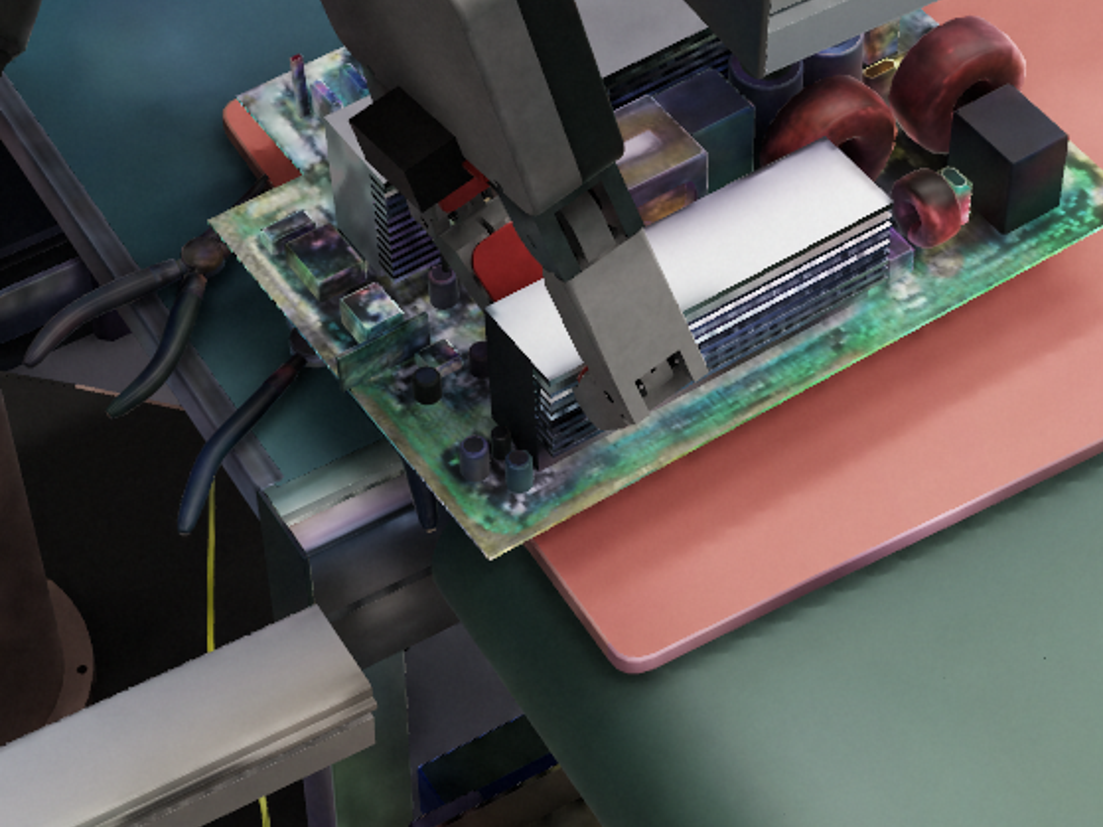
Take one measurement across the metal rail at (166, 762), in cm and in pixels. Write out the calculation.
Actual size ≈ 6.3 cm
Edges: (131, 687), (197, 826)
Size in the image = √((197 − 131)² + (826 − 687)²) = 154 px
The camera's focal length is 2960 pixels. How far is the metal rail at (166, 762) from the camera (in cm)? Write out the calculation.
Depth = focal length × actual size / size in the image = 2960 × 6.3 / 154 = 121.1 cm
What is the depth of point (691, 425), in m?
1.235
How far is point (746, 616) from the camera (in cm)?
124.0
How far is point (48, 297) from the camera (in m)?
2.194
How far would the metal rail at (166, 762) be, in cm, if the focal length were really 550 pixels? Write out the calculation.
Depth = focal length × actual size / size in the image = 550 × 6.3 / 154 = 22.5 cm
